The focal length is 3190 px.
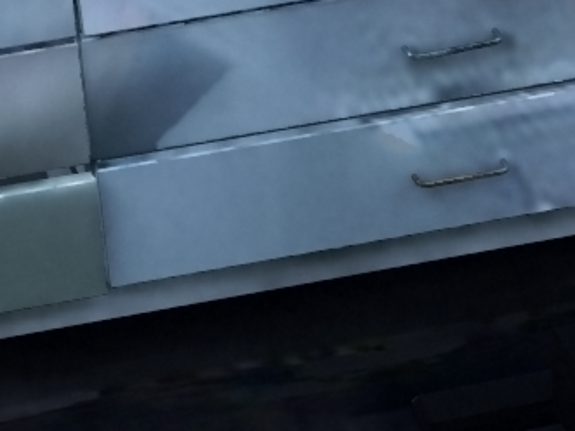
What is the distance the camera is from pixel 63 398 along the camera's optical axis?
337.3 centimetres

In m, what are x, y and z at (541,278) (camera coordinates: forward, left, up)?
(3.525, -0.280, -0.070)

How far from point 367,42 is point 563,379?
0.479 m

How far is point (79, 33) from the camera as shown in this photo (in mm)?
3250

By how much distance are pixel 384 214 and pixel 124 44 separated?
34.8 centimetres

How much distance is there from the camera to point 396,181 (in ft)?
11.063

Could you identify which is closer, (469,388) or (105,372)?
(469,388)

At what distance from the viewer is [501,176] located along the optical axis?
339.7 cm

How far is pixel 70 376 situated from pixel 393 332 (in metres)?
0.351

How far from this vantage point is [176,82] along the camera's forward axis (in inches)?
129.15

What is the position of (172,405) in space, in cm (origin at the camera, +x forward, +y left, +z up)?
(334.4, 12.0, -19.9)

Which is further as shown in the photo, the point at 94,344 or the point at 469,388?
the point at 94,344

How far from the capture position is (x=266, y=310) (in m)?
3.508

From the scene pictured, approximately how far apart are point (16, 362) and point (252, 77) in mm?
423

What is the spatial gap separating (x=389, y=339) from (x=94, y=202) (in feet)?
1.223

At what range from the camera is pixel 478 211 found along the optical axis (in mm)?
3409

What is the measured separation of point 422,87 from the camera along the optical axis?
334.8cm

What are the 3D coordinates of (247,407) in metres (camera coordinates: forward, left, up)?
(3.330, 0.042, -0.200)

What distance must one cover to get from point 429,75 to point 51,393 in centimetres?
52.3

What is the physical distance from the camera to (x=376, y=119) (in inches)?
131.77
